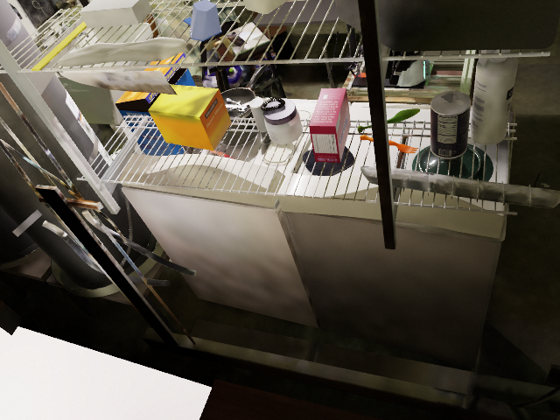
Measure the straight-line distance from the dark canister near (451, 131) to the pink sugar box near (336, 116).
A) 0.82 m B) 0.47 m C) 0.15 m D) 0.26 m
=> D
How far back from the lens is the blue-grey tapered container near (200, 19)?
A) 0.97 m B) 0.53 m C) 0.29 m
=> A
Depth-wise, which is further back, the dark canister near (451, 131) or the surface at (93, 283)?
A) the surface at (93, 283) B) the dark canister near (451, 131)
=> A
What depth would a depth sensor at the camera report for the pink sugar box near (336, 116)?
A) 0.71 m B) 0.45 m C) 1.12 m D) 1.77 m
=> C
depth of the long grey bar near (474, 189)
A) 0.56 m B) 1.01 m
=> B
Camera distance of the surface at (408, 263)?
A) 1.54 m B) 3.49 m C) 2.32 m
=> A
